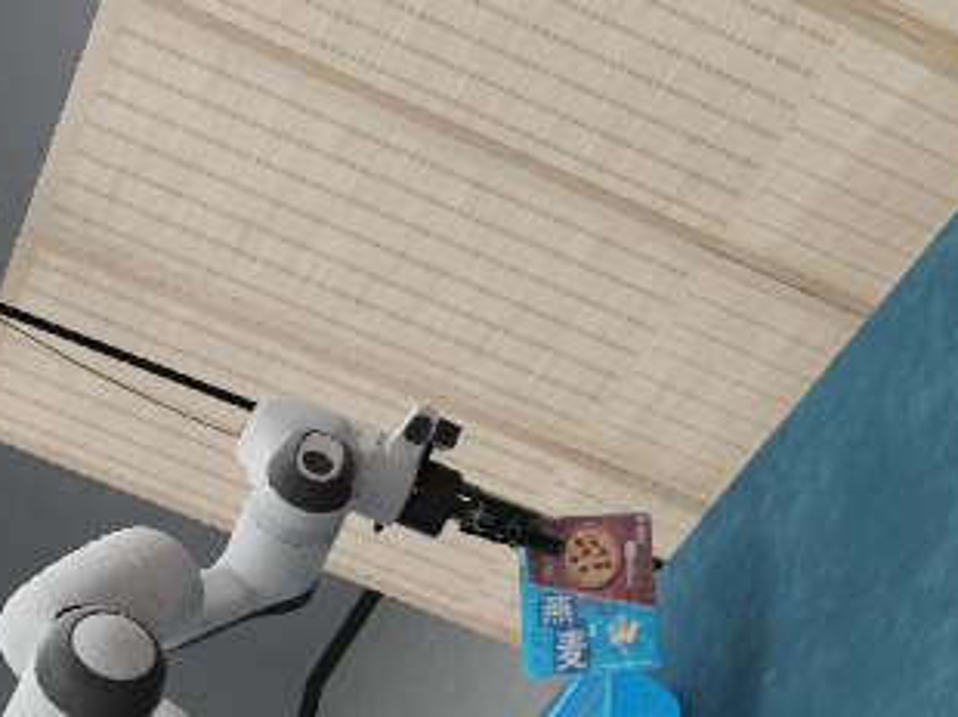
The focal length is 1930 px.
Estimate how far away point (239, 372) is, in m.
3.112
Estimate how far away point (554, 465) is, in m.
3.187
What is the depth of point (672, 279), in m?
2.865
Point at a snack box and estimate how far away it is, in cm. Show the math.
Location: (594, 579)
Endpoints: (582, 516), (592, 673)
Size in pixels = √((592 - 582)² + (673 - 516)²) = 157 px
Actual size ≈ 16.2 cm
Distance from the camera = focal length · actual size / size in pixels = 1930 · 16.2 / 157 = 199.1 cm
